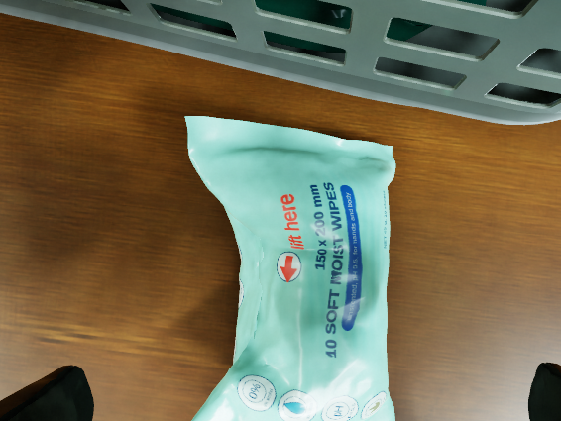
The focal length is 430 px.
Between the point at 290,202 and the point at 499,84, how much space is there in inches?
3.65

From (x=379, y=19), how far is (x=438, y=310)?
118mm

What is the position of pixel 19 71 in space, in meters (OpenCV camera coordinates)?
(-0.116, -0.061, 0.202)

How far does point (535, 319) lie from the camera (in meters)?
0.168

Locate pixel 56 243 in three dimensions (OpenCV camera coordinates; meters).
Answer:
(-0.095, 0.014, 0.188)

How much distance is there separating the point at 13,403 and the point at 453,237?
0.519 feet

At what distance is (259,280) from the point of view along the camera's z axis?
0.509 feet

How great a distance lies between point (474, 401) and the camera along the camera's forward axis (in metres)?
0.165

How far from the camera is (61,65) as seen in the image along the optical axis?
201 millimetres

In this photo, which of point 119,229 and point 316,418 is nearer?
point 316,418

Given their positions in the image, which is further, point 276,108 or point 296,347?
point 276,108

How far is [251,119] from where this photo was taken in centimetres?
19.1

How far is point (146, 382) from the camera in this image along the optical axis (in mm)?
176

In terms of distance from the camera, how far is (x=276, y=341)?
0.465 feet

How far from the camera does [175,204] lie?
0.187 metres

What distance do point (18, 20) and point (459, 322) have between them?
0.236 metres
